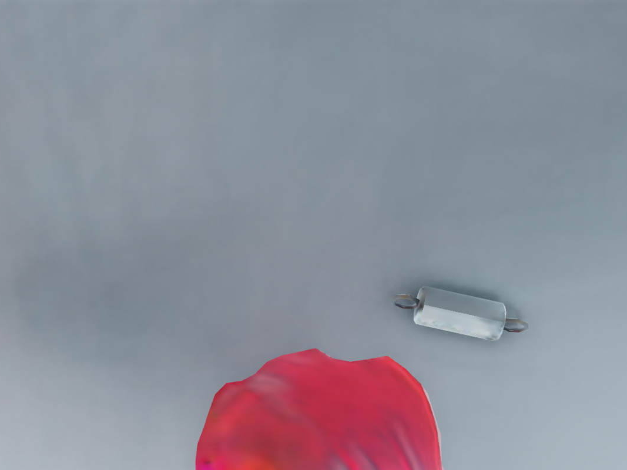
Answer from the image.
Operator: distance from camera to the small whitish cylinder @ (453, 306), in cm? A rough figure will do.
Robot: I'd estimate 16 cm.
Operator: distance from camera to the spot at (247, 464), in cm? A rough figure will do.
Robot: I'd estimate 12 cm.
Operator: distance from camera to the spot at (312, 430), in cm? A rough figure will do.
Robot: I'd estimate 12 cm.
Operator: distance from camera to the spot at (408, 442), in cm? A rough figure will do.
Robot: I'd estimate 11 cm.
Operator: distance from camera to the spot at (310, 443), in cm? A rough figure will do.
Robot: I'd estimate 12 cm.
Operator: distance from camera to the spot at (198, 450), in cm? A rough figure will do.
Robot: I'd estimate 12 cm.
